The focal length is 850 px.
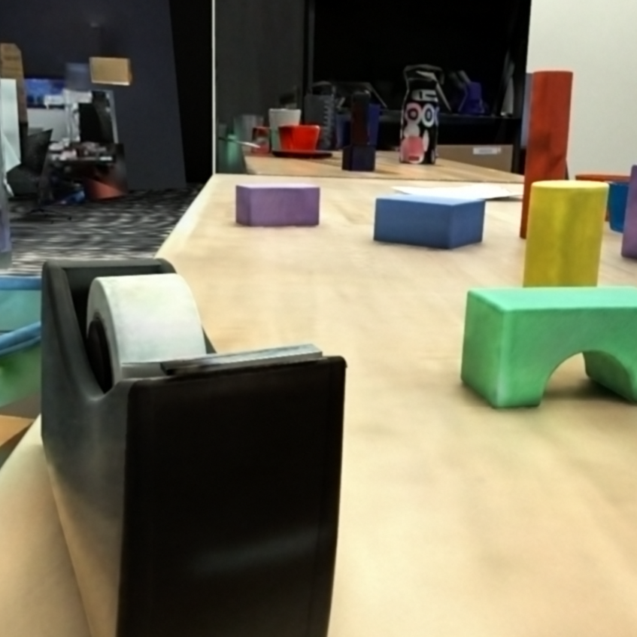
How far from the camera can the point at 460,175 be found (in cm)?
176.4

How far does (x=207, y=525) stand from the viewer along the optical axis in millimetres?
133

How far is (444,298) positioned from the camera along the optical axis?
52.4 centimetres

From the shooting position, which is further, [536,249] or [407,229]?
[407,229]

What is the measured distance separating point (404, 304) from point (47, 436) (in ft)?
0.956

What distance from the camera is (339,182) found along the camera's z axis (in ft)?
4.893

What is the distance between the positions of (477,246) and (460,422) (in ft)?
1.560

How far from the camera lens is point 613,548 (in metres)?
0.213

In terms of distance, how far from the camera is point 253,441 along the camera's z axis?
131 millimetres

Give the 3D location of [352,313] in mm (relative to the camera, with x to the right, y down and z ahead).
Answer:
(19, -3, 473)

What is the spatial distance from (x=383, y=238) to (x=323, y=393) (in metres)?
0.634

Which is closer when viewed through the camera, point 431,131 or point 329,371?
point 329,371

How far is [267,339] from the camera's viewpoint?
0.410 m

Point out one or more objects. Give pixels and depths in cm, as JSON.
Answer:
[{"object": "blue block", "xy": [394, 211], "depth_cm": 74.9}, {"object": "black tape dispenser", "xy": [235, 536], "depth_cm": 13.6}, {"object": "green arch block", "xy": [503, 353], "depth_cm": 31.4}, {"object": "red cylinder block", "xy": [558, 85], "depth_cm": 78.1}, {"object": "yellow cylinder block", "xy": [567, 264], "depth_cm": 43.5}, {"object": "plain purple block", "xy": [284, 198], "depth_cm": 83.9}]

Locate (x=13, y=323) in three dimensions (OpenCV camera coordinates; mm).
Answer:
(-273, 4, 770)

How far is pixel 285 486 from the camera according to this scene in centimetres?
13.6

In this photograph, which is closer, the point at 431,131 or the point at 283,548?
the point at 283,548

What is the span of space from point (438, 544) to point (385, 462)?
5.3cm
